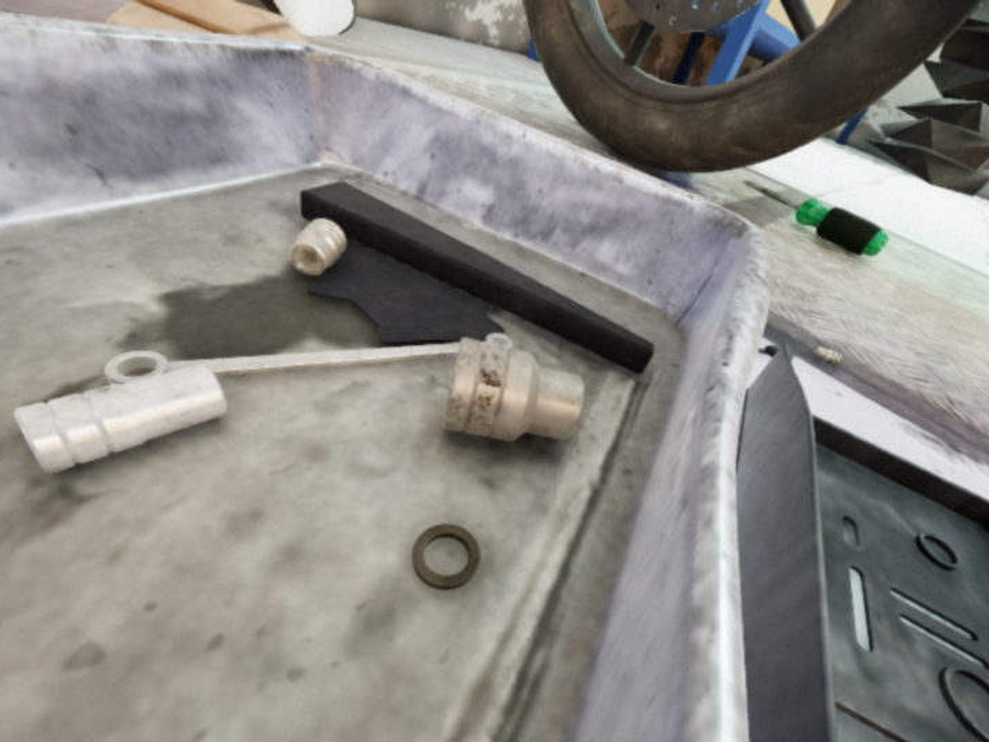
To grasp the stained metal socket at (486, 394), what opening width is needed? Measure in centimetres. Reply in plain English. To fit around the stained metal socket at (486, 394), the fingers should spread 3.0 centimeters.
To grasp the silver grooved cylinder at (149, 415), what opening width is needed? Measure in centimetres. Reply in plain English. To fit around the silver grooved cylinder at (149, 415), the fingers should spread 1.6 centimeters.
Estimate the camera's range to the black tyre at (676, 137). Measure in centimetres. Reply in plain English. The black tyre at (676, 137) lies at roughly 51.6 centimeters from the camera.
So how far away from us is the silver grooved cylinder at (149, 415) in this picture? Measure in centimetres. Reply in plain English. From where the picture was taken, the silver grooved cylinder at (149, 415) is about 11.7 centimeters away.
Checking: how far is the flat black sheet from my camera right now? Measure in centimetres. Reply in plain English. The flat black sheet lies at roughly 19.8 centimeters from the camera.
